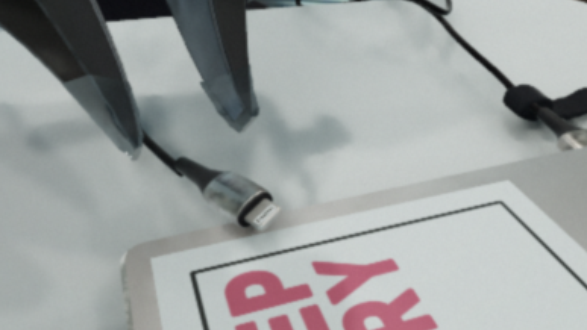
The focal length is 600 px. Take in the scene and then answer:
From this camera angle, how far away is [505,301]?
0.379 feet

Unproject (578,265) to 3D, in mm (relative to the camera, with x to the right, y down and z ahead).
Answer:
(61, 22, 123)

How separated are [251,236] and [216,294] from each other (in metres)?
0.018

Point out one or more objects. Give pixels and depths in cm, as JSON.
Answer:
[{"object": "charging plug", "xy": [243, 208], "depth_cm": 13.2}]

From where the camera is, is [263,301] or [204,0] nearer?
[263,301]

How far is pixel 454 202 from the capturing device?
0.470 feet

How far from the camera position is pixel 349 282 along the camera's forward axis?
121 millimetres

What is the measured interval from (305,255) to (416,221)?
0.092 feet

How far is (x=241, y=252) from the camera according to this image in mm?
130

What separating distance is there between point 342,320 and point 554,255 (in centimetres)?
5.0

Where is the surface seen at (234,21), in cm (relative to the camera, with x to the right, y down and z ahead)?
(-1.5, -3.7, 15.3)

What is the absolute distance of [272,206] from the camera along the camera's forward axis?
0.426 feet

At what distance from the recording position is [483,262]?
12.5 cm

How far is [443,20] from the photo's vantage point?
0.269 meters

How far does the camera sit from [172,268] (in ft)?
0.414
